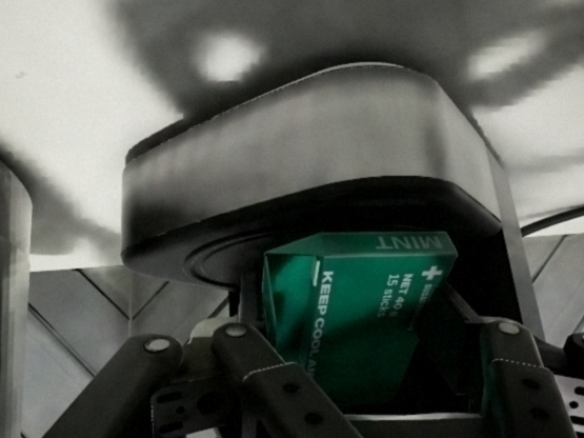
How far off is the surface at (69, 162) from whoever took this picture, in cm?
It's 21.0 cm away.
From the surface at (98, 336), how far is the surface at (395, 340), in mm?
I get 269 mm.
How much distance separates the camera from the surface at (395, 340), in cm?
Roughly 17.0 cm from the viewpoint.
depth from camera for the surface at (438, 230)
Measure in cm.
That's 17.6 cm.
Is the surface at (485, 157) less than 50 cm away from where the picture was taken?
yes
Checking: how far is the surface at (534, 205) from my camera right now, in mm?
Close to 322 mm.
